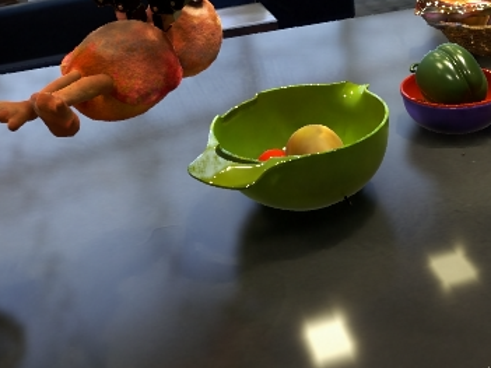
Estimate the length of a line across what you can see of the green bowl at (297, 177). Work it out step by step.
True size ≈ 18.2 cm
Edges: (201, 154), (387, 141)
Apparent size = √((387 − 201)² + (154 − 141)²) = 186 px
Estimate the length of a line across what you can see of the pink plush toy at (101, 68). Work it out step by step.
True size ≈ 7.3 cm
Edges: (83, 40), (134, 117)
Apparent size = √((134 − 83)² + (117 − 40)²) = 92 px
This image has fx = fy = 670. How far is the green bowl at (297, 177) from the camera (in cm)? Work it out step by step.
Depth = focal length × true size / apparent size = 670 × 18.2 / 186 = 65.6 cm
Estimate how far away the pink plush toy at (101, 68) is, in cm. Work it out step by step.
Depth = focal length × true size / apparent size = 670 × 7.3 / 92 = 53.2 cm
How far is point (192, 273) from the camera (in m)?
0.622
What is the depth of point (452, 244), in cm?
62.6
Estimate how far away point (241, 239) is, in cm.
66.6
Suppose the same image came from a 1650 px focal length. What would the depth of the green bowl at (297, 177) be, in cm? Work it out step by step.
Depth = focal length × true size / apparent size = 1650 × 18.2 / 186 = 161.5 cm
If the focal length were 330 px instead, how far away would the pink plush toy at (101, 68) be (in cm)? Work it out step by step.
Depth = focal length × true size / apparent size = 330 × 7.3 / 92 = 26.2 cm
